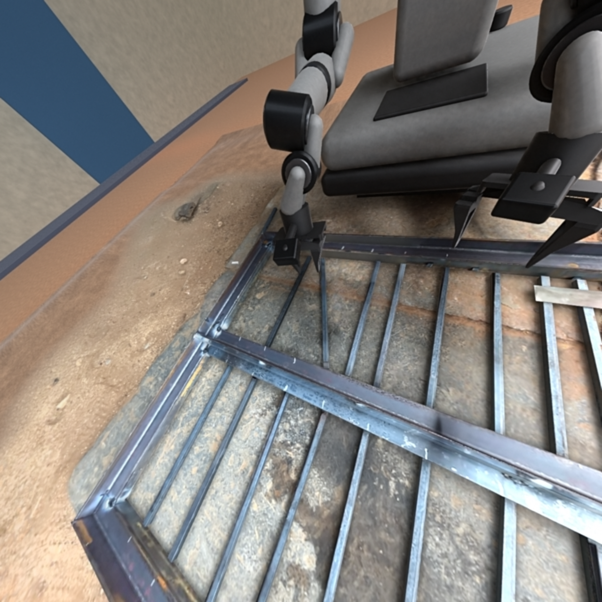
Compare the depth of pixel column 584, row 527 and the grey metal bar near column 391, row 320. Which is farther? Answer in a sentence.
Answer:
Between pixel column 584, row 527 and the grey metal bar near column 391, row 320, the more distant from the lens is the grey metal bar near column 391, row 320.
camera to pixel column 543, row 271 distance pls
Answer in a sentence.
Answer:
Seen from the camera, pixel column 543, row 271 lies at a depth of 34.1 centimeters.
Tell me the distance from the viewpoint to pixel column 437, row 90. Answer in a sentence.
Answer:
In this image, the depth of pixel column 437, row 90 is roughly 40.1 centimeters.
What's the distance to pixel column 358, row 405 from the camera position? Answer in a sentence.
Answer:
From the lens, pixel column 358, row 405 is about 29.0 centimeters away.
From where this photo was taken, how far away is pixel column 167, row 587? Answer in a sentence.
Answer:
The distance between the lens and pixel column 167, row 587 is 26.9 centimeters.
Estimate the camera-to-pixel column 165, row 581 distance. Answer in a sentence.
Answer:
From where the picture was taken, pixel column 165, row 581 is about 27.4 centimeters away.
